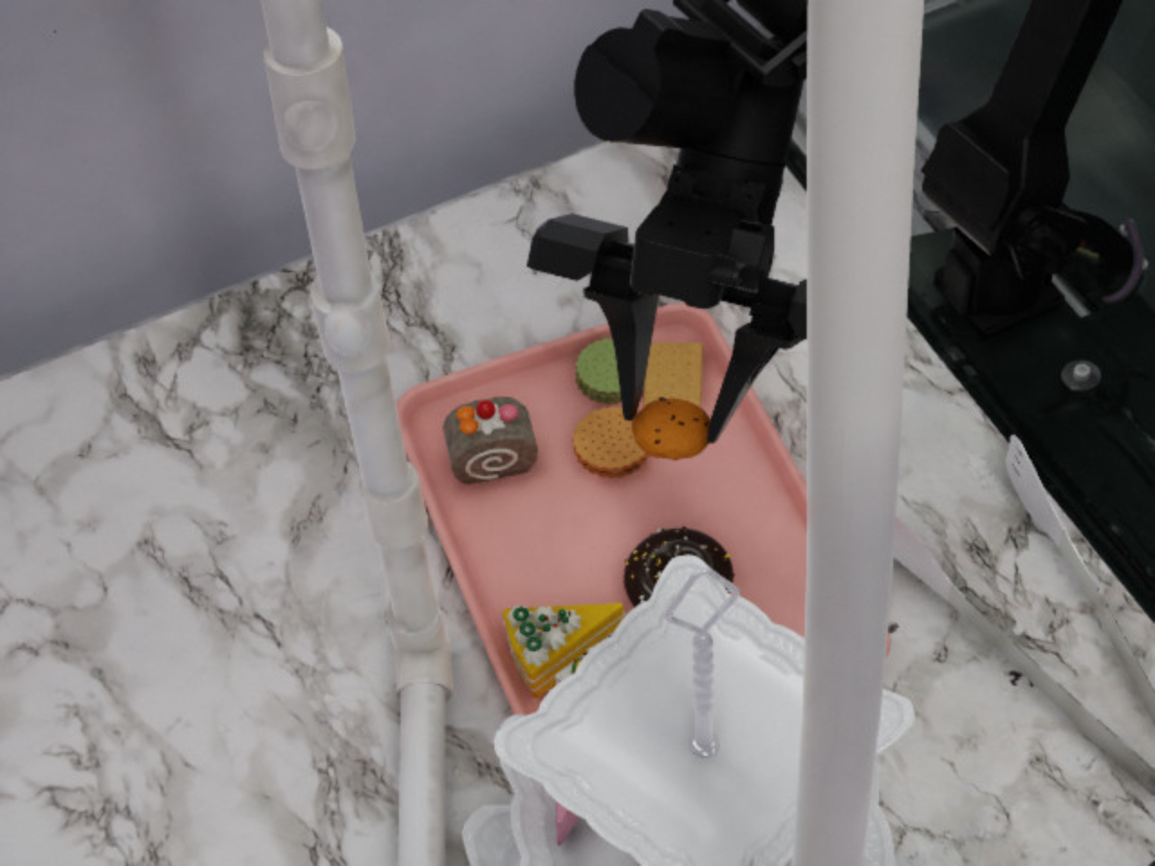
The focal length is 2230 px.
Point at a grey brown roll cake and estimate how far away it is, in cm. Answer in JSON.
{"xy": [470, 444], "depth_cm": 139.4}
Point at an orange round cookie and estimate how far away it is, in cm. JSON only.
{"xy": [666, 417], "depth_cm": 122.9}
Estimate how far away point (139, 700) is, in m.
1.340
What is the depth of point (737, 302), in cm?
120.3
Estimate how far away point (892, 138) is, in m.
0.510
